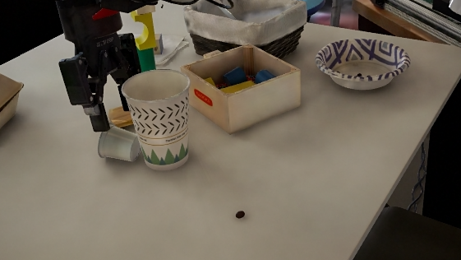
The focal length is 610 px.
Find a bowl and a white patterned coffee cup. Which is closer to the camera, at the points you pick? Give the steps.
Bowl: pixel (394, 63), depth: about 101.0 cm
White patterned coffee cup: pixel (164, 92), depth: about 83.5 cm
Depths: 83.5 < 101.0
Answer: white patterned coffee cup
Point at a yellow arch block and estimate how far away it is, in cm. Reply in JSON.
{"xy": [145, 42], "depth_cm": 101.0}
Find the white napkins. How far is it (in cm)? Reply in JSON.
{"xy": [177, 43], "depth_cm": 117.0}
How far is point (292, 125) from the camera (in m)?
0.894
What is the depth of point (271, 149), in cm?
84.4
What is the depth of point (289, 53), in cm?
110.3
